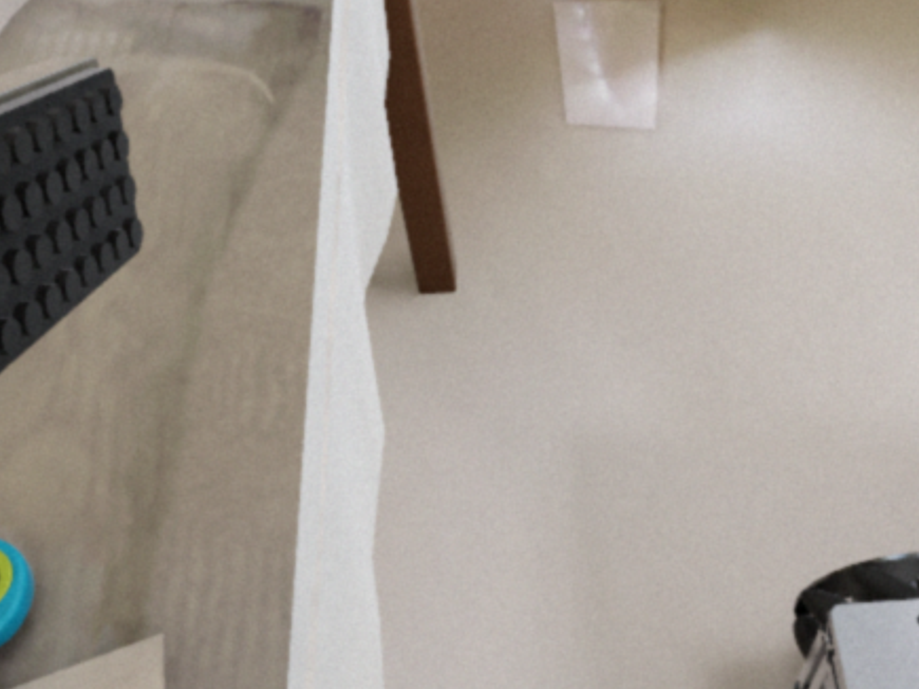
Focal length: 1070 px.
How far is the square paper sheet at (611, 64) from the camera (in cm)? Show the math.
True size ≈ 14.1 cm
Edge pixels: (559, 64), (659, 64)
Size in pixels = 659 − 559 = 100 px
Distance from the camera = focal length × true size / size in pixels = 1070 × 14.1 / 100 = 150.9 cm
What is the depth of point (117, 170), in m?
0.113
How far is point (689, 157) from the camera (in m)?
1.414
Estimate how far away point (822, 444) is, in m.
1.142
